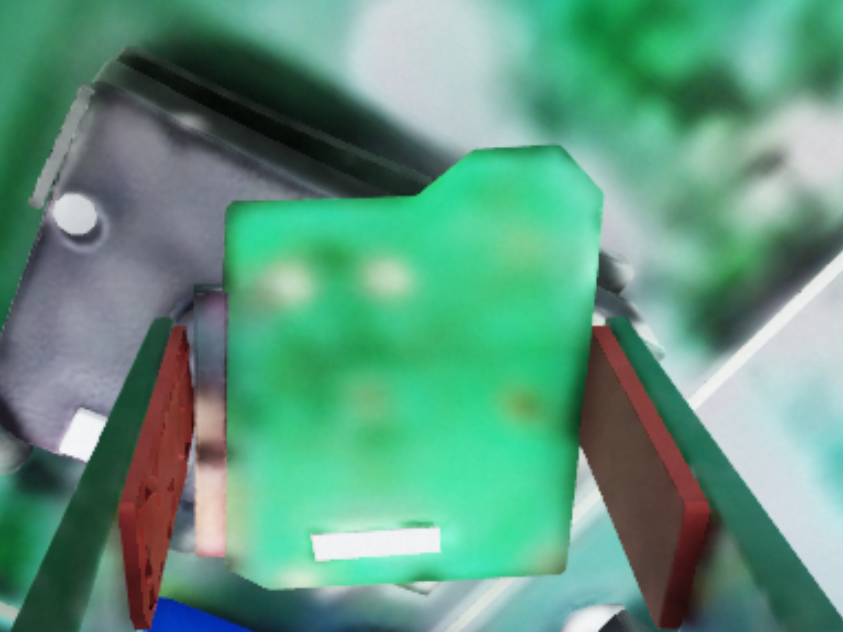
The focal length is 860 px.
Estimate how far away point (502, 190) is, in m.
0.129
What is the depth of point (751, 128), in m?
0.218
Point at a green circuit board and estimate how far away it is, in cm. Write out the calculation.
Pixel: (439, 371)
Opposite edges: (194, 371), (587, 364)
Apparent span = √((587 - 194)² + (371 - 364)²) = 393 px
Physical span ≈ 6.4 cm
Depth = focal length × physical span / apparent span = 860 × 6.4 / 393 = 14.0 cm
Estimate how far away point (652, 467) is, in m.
0.114
